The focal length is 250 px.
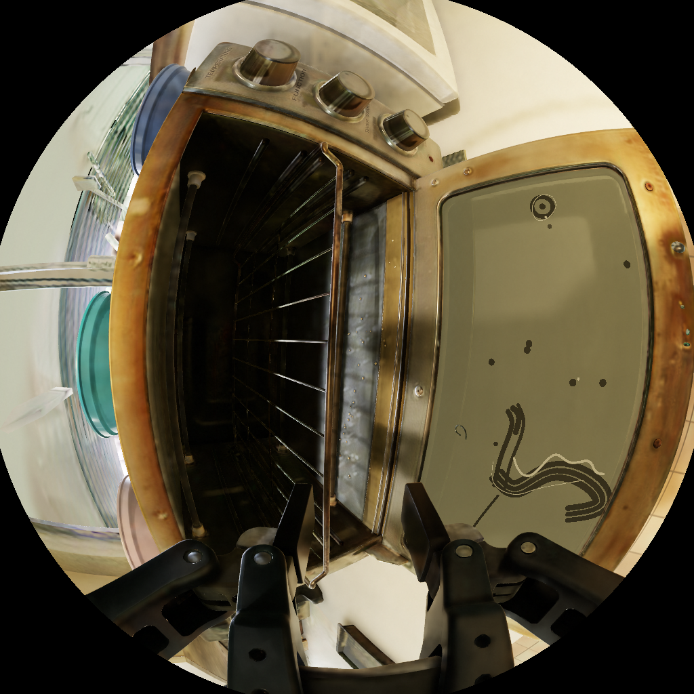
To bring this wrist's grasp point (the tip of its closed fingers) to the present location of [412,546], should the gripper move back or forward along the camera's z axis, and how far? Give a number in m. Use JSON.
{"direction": "back", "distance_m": 0.024}

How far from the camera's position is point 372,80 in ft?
0.51

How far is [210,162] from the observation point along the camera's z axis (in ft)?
0.42

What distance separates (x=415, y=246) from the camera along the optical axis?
0.18 meters

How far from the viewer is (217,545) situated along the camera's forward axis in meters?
0.15

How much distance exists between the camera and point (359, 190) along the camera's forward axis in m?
0.18

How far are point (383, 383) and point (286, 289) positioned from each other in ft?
0.74

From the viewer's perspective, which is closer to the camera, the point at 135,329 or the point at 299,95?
the point at 135,329

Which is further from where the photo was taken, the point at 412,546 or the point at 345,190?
the point at 345,190

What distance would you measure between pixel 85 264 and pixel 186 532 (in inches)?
24.03

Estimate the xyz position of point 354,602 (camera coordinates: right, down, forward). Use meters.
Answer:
(0.017, 0.549, 0.334)

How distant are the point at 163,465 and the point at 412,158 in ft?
1.08

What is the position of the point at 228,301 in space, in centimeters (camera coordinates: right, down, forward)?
(-18.6, -7.2, 35.6)

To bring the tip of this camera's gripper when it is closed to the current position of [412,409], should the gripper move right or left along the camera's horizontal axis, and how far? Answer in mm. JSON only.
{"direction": "right", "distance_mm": 44}

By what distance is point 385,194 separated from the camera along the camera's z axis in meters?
0.19

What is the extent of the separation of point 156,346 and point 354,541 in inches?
9.94

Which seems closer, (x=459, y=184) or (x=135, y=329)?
(x=135, y=329)

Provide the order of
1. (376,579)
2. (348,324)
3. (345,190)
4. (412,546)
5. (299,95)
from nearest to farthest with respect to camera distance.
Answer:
1. (412,546)
2. (299,95)
3. (345,190)
4. (348,324)
5. (376,579)

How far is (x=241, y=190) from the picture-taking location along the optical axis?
170 millimetres

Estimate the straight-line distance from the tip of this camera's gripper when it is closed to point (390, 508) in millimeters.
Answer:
130

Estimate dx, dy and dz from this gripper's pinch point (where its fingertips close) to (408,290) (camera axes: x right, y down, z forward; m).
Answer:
(0.042, -0.109, 0.091)

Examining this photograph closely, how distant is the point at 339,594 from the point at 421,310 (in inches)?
25.44

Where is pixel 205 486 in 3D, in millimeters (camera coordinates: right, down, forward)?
(-174, 172, 239)

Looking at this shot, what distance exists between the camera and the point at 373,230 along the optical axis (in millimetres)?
214

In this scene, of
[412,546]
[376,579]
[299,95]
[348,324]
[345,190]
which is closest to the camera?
[412,546]

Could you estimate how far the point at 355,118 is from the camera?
126 millimetres

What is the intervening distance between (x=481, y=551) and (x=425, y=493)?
0.04m
